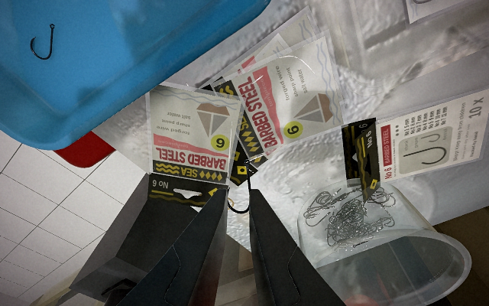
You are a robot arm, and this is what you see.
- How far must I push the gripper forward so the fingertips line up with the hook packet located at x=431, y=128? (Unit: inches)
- Roughly 3 in.
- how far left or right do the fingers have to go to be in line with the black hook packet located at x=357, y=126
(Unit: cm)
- Right 10 cm.
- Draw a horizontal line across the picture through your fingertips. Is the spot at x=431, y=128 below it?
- No.
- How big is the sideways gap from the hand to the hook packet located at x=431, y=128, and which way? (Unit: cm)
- Right 15 cm.
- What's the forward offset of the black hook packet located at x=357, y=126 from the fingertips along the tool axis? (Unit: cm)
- Roughly 9 cm.
